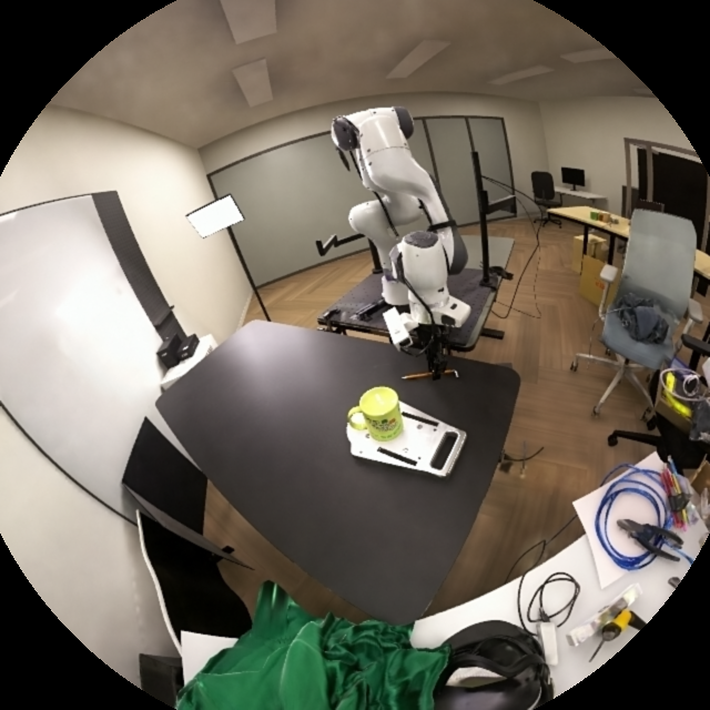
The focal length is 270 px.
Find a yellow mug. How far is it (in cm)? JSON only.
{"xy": [377, 414], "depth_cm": 54.5}
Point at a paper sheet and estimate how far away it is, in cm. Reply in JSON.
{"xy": [621, 503], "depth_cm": 31.4}
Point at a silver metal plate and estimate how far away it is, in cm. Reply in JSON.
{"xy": [432, 433], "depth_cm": 58.3}
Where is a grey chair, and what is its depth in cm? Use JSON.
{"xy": [648, 264], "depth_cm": 85.9}
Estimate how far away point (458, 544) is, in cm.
39.0
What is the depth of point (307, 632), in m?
0.271
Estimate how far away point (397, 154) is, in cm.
46.6
